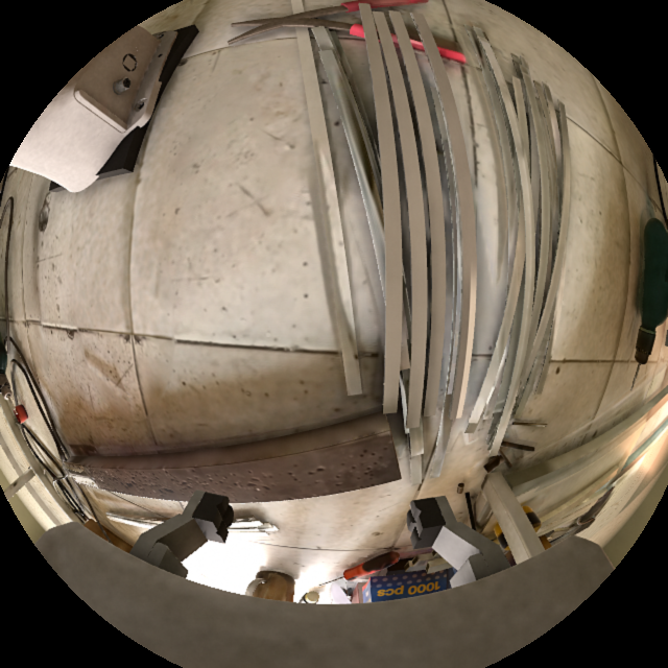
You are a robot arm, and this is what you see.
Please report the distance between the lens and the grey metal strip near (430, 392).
Approximately 201mm.

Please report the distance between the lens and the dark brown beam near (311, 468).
Approximately 188mm.

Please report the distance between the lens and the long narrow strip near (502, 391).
Approximately 197mm.

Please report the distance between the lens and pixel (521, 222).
Approximately 158mm.

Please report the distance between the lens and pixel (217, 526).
Approximately 72mm.

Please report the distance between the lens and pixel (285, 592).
Approximately 259mm.

